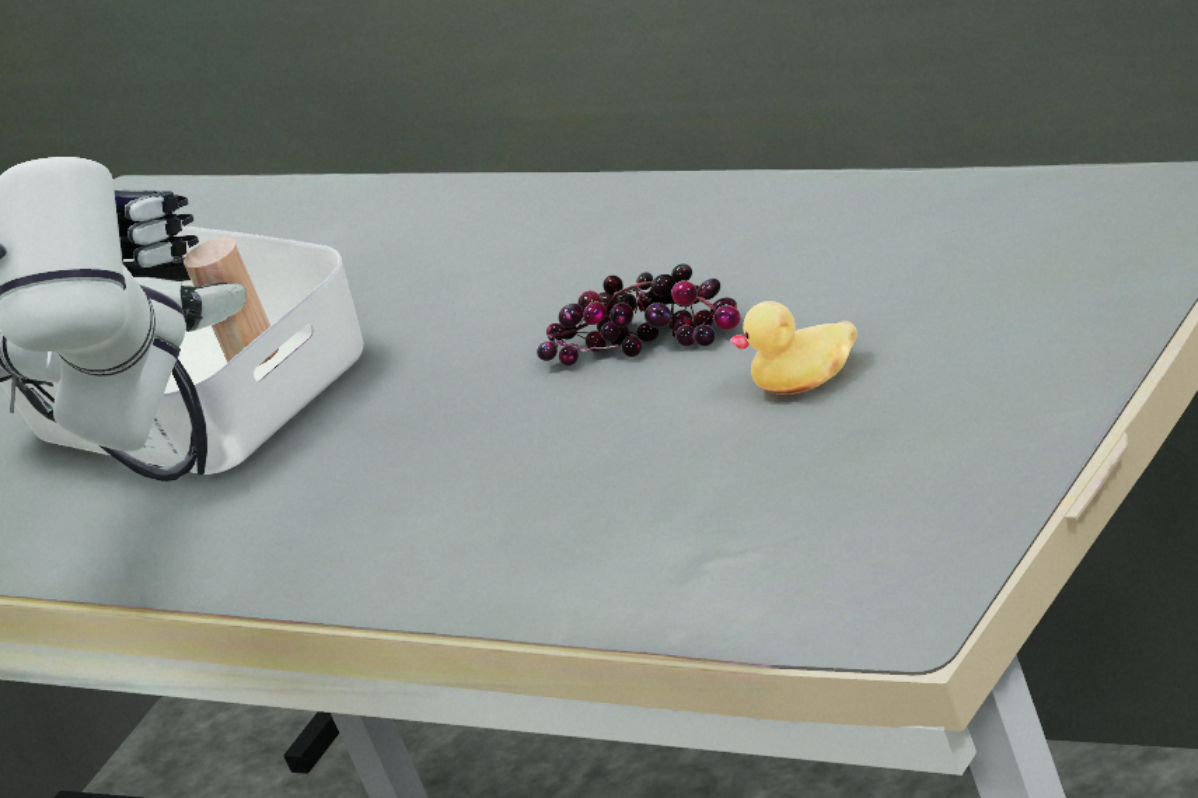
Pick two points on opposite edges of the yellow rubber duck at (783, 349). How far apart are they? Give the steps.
Physical span ≈ 8.6 cm
Endpoints: (732, 336), (843, 366)
Apparent span = sqrt((843 - 732)^2 + (366 - 336)^2) = 115 px
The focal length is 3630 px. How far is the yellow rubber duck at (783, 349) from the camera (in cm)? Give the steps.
Distance from the camera = focal length * physical span / apparent span = 3630 * 8.6 / 115 = 271.5 cm
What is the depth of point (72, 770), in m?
4.04
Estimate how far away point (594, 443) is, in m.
2.77
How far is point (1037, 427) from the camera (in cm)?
258.2
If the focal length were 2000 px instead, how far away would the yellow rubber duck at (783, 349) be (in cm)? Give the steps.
Distance from the camera = focal length * physical span / apparent span = 2000 * 8.6 / 115 = 149.6 cm
